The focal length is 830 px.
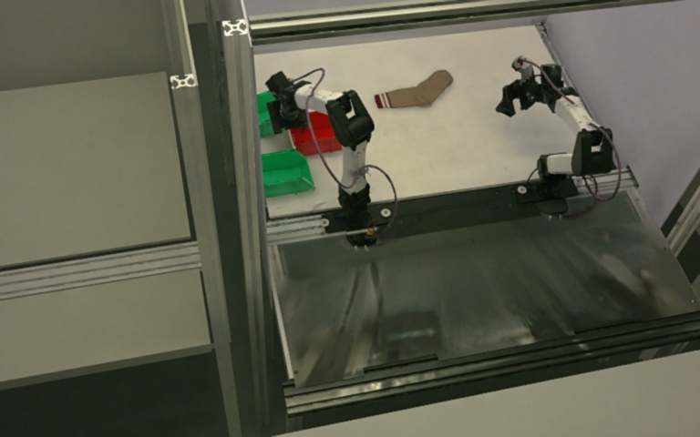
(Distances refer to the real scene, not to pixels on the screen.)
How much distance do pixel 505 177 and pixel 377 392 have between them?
0.853 m

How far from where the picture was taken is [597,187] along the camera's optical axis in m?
2.542

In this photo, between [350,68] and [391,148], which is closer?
[391,148]

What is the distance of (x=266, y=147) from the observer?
2638mm

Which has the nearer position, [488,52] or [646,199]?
[646,199]

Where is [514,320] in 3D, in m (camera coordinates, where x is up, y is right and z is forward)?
(-0.284, 0.460, 2.306)

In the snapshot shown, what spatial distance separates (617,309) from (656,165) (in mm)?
482

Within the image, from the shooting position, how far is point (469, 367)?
87.29 inches

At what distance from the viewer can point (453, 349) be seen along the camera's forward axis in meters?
2.240

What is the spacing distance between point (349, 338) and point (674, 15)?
1.278 m

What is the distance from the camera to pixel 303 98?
2.279 metres

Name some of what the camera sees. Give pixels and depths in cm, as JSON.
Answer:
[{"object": "brown socks", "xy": [419, 95], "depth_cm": 279.2}]

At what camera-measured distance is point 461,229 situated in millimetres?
2485

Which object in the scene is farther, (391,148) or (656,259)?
(391,148)

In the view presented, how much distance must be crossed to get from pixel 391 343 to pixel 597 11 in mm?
1338

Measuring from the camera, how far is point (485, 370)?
222.2 centimetres

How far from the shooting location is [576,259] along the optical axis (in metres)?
2.442

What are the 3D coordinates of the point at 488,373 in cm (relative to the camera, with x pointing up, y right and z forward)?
(-41.6, 36.9, 220.9)
